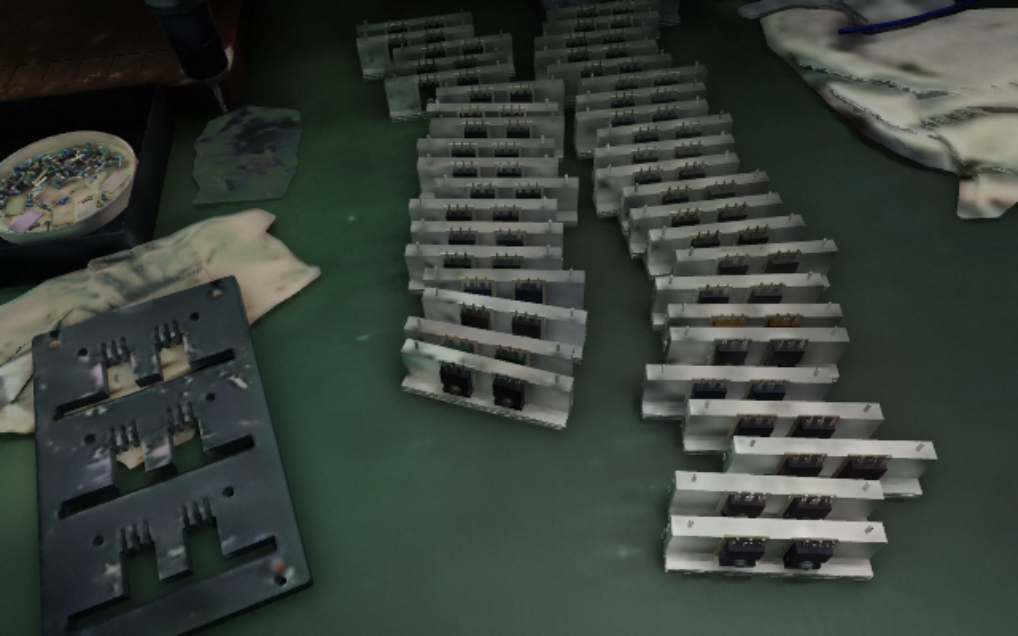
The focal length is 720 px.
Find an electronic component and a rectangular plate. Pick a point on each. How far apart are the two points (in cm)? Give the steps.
Electronic component: pixel (726, 546), depth ≈ 32.0 cm
Rectangular plate: pixel (105, 530), depth ≈ 34.8 cm
Gap across the image ≈ 29.3 cm
Depth gap = 34.8 - 32.0 = 2.8 cm
Total distance = √(gap across the image² + depth gap²) = √(29.3² + 2.8²) = 29.4 cm
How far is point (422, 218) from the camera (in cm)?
43.5
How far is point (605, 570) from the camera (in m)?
0.339
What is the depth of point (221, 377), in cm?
39.7
